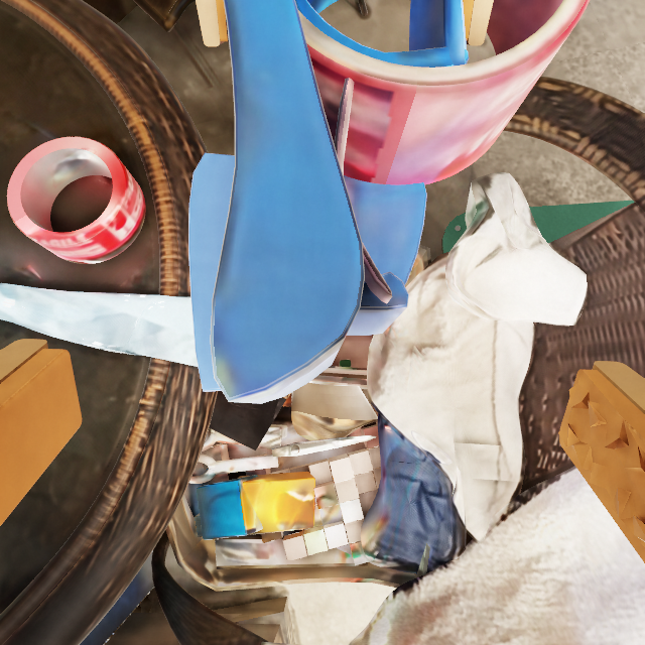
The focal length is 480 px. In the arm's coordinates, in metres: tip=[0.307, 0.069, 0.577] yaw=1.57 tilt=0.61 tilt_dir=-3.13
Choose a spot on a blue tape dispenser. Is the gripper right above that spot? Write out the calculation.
Blue tape dispenser: pixel (275, 320)
Going straight down, the gripper lands at: (318, 420)
Offset right in the picture ≈ -0.009 m
Offset up in the picture ≈ 0.015 m
Picture right, in the arm's axes = (cos(yaw), sin(yaw)) = (cos(1.57), sin(1.57)) = (0.001, 1.000)
Picture up, in the arm's axes = (-sin(yaw), cos(yaw)) = (-1.000, 0.001)
Move = offset right * picture right + offset up * picture up = -0.009 * (0.001, 1.000) + 0.015 * (-1.000, 0.001) = (-0.015, -0.009) m
New position = tip + move = (0.307, 0.069) + (-0.015, -0.009) = (0.292, 0.060) m
Length of the move = sqrt((-0.015)^2 + (-0.009)^2) = 0.017 m
Lined up (within 0.02 m)? 0.017 < 0.02, so yes
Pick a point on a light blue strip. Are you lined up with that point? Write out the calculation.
Light blue strip: pixel (110, 313)
Going straight down, the gripper lands at: (318, 420)
Offset right in the picture ≈ -0.184 m
Offset up in the picture ≈ 0.082 m
Picture right, in the arm's axes = (cos(yaw), sin(yaw)) = (cos(1.57), sin(1.57)) = (0.001, 1.000)
Picture up, in the arm's axes = (-sin(yaw), cos(yaw)) = (-1.000, 0.001)
Move = offset right * picture right + offset up * picture up = -0.184 * (0.001, 1.000) + 0.082 * (-1.000, 0.001) = (-0.082, -0.184) m
New position = tip + move = (0.307, 0.069) + (-0.082, -0.184) = (0.225, -0.115) m
Length of the move = sqrt((-0.082)^2 + (-0.184)^2) = 0.201 m
Lined up (within 0.02 m)? 0.201 >= 0.02, so no
